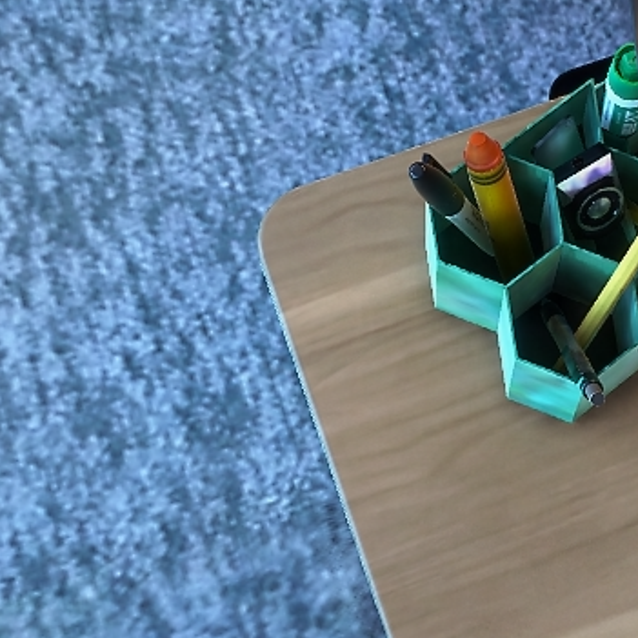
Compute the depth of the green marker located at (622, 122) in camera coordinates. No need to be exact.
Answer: Estimated at 1.00 m.
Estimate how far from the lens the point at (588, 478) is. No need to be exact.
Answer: Approximately 1.04 m.
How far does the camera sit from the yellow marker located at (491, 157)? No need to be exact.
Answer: I'd say 0.96 m.
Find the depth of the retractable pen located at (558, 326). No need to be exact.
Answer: 1.01 m or so.
